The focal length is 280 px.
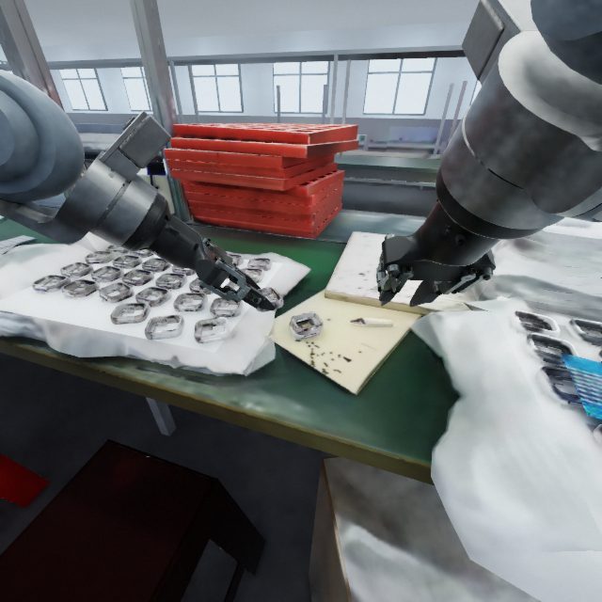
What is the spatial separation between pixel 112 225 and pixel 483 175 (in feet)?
0.96

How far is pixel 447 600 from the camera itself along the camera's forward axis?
1.143 ft

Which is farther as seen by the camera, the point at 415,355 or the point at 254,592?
the point at 254,592

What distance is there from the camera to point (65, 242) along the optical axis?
0.26 m

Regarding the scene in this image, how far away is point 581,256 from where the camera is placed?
1.240ft

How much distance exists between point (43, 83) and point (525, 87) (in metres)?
0.77

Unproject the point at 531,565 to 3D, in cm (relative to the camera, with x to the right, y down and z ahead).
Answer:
(16.2, 18.6, 19.4)

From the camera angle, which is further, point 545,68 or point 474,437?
point 474,437

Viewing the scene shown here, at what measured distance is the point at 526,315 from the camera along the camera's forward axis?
39.1 centimetres

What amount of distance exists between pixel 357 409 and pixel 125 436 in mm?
1120

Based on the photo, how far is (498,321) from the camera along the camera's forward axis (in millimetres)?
393

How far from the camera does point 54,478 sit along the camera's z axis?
0.95 metres

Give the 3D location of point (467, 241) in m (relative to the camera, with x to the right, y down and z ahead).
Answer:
(0.107, -0.039, 0.179)

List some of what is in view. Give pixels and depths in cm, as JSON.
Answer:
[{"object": "beige sheet", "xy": [362, 356], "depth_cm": 41.9}, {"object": "red tray", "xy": [175, 144], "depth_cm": 78.8}]

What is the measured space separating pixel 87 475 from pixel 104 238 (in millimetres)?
532

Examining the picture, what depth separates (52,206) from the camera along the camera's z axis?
109.2 cm

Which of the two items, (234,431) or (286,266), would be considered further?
(234,431)

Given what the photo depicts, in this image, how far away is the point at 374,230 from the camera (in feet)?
3.01
